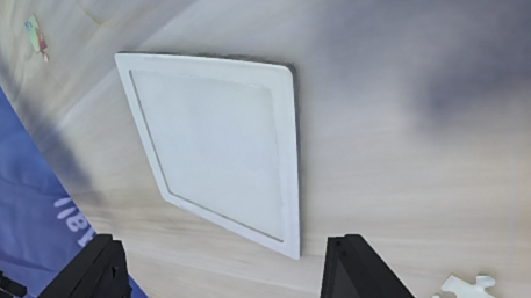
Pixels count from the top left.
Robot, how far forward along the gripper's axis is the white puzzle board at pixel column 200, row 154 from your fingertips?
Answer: 12.1 centimeters from the fingertips.
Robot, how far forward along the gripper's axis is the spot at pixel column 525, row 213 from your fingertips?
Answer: 2.4 centimeters from the fingertips.
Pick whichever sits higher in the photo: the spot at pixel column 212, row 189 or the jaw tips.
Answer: In the photo, the spot at pixel column 212, row 189 appears higher than the jaw tips.
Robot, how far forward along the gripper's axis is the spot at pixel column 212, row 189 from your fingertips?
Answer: 12.9 centimeters from the fingertips.
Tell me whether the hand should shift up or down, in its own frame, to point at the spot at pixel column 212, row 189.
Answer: Shift down.
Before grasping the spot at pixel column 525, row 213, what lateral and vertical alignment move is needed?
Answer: About 10.2 centimeters right and 0.1 centimeters up.
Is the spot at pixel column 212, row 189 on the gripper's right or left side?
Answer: The answer is left.
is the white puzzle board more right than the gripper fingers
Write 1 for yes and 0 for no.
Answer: 0
